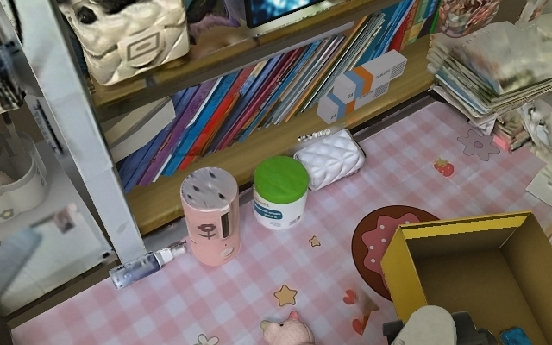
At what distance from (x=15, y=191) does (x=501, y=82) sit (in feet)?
2.873

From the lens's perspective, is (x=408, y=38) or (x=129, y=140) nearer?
(x=129, y=140)

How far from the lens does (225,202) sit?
639mm

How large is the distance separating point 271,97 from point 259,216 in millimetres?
207

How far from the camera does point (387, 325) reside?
1.105 ft

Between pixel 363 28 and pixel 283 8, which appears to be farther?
pixel 363 28

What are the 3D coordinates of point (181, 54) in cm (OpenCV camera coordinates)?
(-11.0, -13.7, 55.6)

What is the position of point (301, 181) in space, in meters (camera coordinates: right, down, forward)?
(0.040, 0.014, 0.745)

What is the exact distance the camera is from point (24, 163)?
774 mm

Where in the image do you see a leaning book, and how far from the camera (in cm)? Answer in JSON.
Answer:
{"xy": [248, 84], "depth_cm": 77.1}

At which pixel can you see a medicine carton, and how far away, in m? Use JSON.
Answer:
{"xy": [352, 84], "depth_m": 0.860}

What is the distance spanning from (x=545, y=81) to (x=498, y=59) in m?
0.096

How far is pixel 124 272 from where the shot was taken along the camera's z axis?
71.0 centimetres

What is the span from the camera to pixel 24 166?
778mm

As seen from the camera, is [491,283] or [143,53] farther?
[491,283]

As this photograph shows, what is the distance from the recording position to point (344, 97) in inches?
34.45

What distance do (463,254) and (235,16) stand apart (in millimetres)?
521

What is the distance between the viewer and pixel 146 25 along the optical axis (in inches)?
19.66

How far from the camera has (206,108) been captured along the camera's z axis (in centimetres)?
74.7
